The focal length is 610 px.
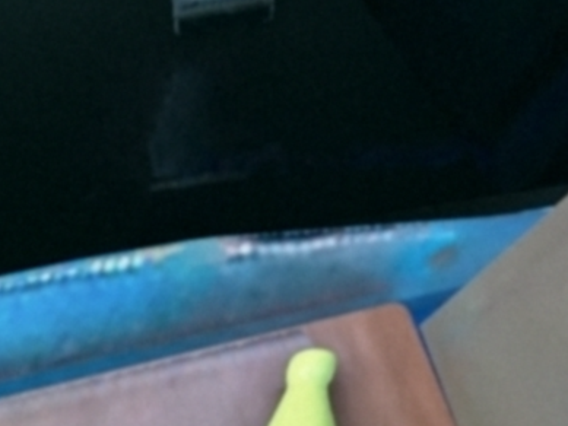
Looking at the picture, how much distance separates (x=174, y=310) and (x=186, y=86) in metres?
0.14

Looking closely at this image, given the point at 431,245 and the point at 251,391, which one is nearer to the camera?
the point at 251,391

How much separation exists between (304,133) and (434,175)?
0.07 metres

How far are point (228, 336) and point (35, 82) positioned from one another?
0.18 metres

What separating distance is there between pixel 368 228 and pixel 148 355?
10.1cm

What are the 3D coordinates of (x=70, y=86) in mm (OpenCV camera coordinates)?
(-110, -65, 324)

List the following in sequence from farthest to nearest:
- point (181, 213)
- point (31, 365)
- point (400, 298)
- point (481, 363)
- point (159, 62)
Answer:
point (159, 62)
point (181, 213)
point (400, 298)
point (31, 365)
point (481, 363)

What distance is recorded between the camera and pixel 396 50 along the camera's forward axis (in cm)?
35.9

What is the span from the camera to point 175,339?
0.743 feet

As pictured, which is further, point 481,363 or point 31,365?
point 31,365

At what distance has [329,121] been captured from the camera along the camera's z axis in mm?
325

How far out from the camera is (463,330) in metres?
0.20

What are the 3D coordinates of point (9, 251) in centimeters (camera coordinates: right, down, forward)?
(-12.0, 1.7, 26.9)

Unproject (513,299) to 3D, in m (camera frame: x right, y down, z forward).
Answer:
(0.068, 0.026, 0.177)

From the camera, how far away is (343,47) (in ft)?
1.17

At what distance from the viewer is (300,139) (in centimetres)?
31.6

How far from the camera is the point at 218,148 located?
30.9 cm

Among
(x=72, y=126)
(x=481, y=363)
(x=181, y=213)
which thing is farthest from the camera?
(x=72, y=126)

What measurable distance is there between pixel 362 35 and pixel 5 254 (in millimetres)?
228

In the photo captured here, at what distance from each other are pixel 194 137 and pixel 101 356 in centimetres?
13.0

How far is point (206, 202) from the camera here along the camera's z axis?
0.29 meters

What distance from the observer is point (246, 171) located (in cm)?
30.3

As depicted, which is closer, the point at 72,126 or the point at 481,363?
the point at 481,363
